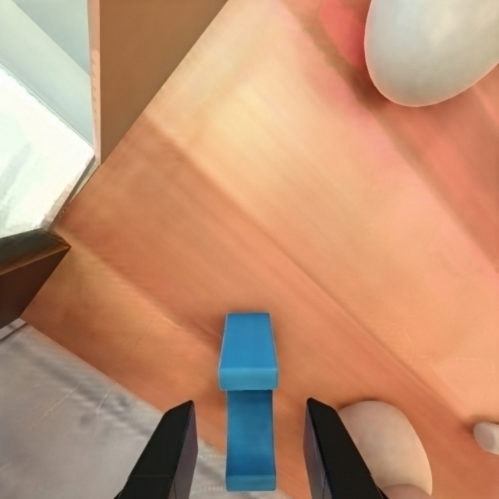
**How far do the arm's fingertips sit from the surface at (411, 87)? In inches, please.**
5

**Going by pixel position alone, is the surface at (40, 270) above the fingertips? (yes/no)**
Yes.

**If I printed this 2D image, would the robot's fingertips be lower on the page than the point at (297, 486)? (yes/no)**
No.

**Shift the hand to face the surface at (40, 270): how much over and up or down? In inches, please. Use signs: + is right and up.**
(-3, +2)

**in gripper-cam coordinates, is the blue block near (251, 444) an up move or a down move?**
down

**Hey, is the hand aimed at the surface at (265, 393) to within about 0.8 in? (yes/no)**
Yes.

